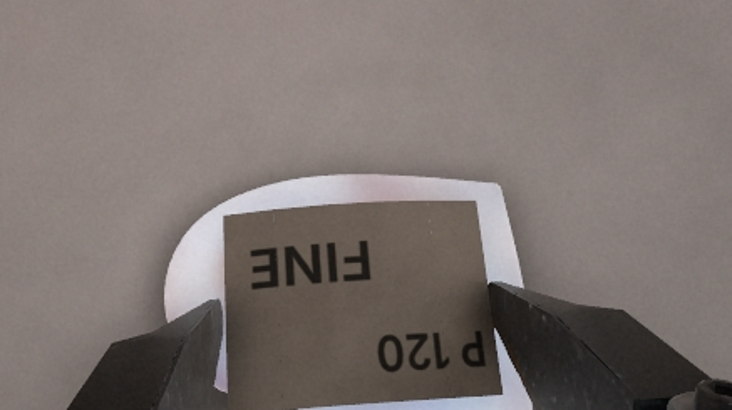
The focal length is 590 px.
How far sideways, vertically and forward or back is point (546,54) from the tool tip (centimetres)? -> Right: 5.5 cm, up: 5.2 cm, forward: 4.6 cm.
Starting from the current fingertip position, how should the arm move in the gripper frame to reach point (141,216) (centimetres)? -> Left: 5.1 cm, up: 1.4 cm, forward: 2.3 cm.
